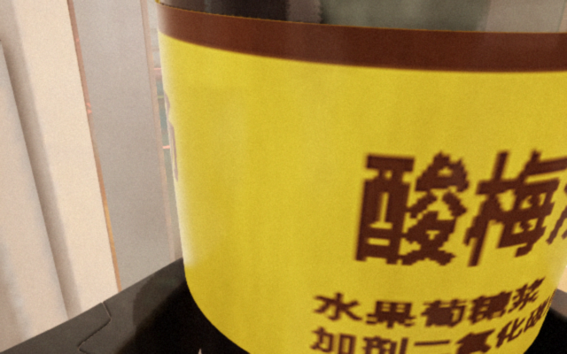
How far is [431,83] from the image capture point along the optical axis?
0.039 m

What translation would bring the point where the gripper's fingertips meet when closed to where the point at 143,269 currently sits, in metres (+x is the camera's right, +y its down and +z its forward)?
(-0.178, 0.086, 0.424)

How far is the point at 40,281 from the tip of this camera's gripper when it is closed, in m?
0.121

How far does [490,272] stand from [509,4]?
2.8cm

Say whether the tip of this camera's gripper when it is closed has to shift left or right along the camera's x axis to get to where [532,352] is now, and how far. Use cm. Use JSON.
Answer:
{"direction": "right", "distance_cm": 3.4}

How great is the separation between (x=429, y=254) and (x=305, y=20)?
0.027 m

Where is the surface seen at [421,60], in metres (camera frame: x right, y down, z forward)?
(0.012, -0.010, 0.038)

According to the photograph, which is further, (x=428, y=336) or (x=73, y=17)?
(x=73, y=17)

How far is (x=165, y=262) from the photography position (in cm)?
54.8

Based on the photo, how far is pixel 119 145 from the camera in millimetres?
464

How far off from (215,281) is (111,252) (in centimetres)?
18.6

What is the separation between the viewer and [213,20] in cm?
4.5

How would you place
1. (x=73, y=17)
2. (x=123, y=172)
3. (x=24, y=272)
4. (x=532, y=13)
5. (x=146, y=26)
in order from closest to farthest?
(x=532, y=13) < (x=24, y=272) < (x=73, y=17) < (x=146, y=26) < (x=123, y=172)

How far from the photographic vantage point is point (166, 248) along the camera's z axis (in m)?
0.542

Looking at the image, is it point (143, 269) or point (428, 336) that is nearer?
point (428, 336)

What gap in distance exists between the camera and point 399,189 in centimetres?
4.4

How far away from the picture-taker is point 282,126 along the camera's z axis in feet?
0.145

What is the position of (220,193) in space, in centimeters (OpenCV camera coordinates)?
(-0.8, 0.2, 5.3)

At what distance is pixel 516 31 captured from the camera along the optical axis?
3.8cm

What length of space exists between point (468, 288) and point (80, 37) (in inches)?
17.15

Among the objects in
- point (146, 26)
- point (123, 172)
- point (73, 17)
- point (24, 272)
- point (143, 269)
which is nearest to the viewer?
point (24, 272)

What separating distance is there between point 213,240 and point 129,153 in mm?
444

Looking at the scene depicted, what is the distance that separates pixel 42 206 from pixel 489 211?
0.171m

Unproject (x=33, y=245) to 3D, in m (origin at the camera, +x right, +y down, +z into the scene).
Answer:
(-0.092, 0.025, 0.165)

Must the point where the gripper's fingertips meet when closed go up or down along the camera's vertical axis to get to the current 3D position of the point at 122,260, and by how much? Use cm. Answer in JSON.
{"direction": "down", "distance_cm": 7.2}

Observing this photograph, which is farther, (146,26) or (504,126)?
(146,26)

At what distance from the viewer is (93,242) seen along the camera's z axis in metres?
0.205
